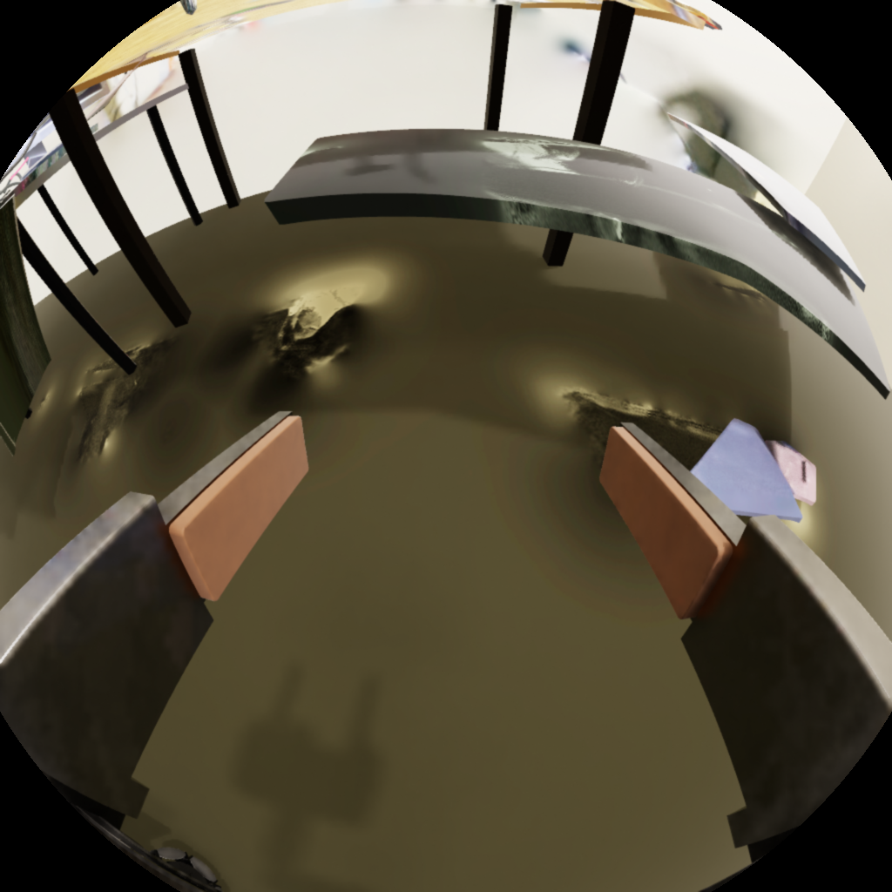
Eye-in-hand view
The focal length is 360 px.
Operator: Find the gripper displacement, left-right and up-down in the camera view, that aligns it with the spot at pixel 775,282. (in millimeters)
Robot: Adjust 332 mm to the right and 94 mm up.
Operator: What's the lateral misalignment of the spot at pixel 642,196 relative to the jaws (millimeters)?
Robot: Best guess: 202 mm to the right.
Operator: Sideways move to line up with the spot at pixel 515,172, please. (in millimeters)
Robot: Looks like 58 mm to the right.
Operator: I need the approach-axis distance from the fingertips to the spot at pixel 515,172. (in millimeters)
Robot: Estimated 316 mm.
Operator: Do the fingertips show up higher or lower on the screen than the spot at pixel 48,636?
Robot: The fingertips are higher in the image.
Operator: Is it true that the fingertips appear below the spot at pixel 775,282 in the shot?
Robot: Yes.
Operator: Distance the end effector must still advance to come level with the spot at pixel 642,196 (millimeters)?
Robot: Something like 306 mm.
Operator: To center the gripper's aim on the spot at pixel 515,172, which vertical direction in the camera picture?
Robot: Nudge it up.
